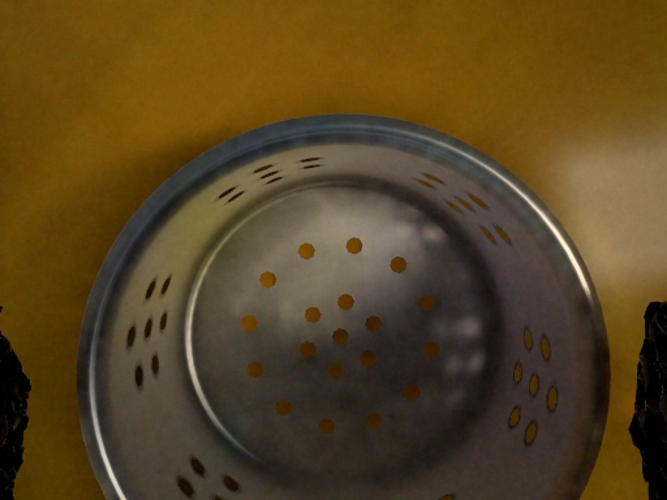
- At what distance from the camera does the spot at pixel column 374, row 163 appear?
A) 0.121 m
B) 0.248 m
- A) 0.121 m
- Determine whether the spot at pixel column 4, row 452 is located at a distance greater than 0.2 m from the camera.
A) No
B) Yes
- A) No
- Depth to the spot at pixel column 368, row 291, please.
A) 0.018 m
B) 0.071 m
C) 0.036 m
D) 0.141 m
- D) 0.141 m
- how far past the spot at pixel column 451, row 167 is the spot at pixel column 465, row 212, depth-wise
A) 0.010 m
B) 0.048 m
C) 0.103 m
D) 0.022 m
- D) 0.022 m
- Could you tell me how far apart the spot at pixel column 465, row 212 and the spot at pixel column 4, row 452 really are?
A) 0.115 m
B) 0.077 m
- B) 0.077 m
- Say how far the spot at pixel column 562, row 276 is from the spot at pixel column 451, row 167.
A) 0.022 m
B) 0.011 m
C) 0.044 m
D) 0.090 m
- A) 0.022 m
